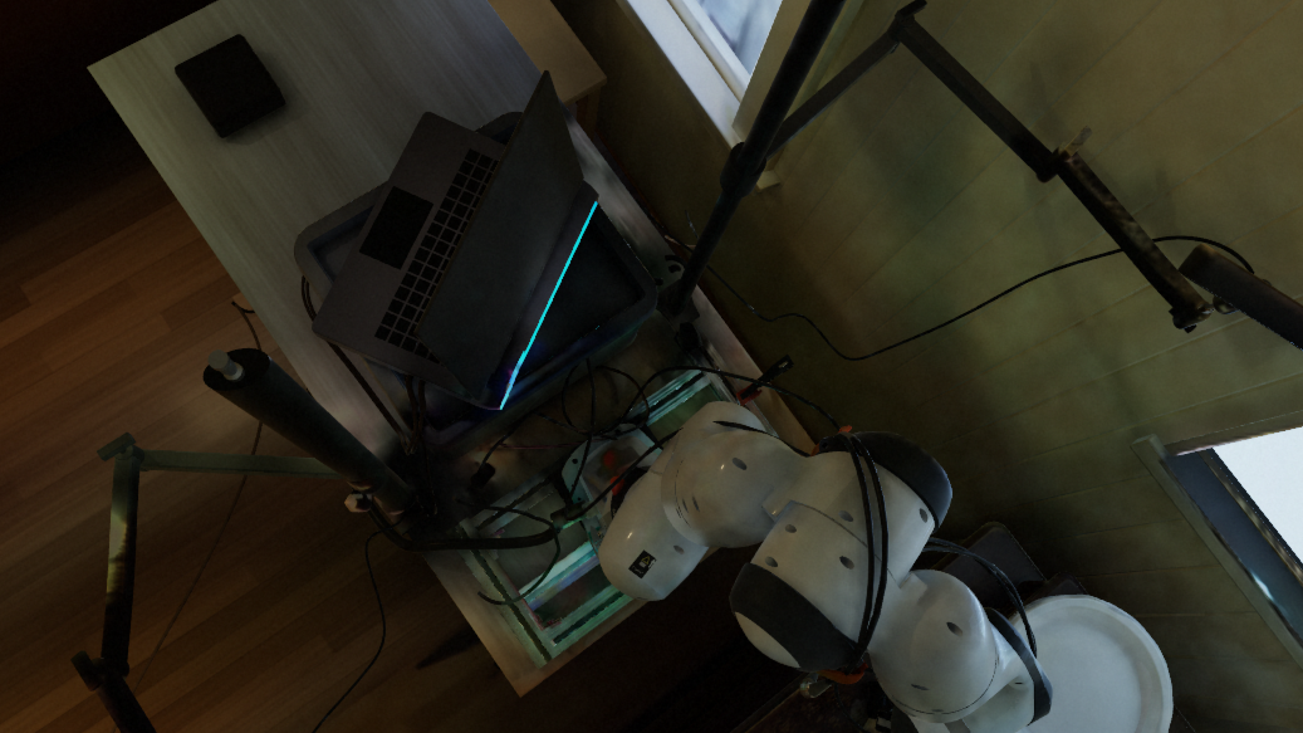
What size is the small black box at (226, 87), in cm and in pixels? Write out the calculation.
Actual size: about 11.9 cm
Edges: (198, 106), (262, 64)
Apparent size = sqrt((262 - 198)^2 + (106 - 64)^2) = 77 px
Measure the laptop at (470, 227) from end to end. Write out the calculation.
Actual size: about 42.6 cm
Edges: (403, 373), (544, 70)
Apparent size = sqrt((544 - 403)^2 + (373 - 70)^2) = 334 px
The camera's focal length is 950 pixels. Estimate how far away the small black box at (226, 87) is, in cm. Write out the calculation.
Depth = focal length * actual size / apparent size = 950 * 11.9 / 77 = 146.8 cm
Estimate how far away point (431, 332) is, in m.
1.04
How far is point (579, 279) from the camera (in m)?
1.35
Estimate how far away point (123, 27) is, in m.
1.97
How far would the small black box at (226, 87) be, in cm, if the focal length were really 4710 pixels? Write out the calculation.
Depth = focal length * actual size / apparent size = 4710 * 11.9 / 77 = 727.9 cm
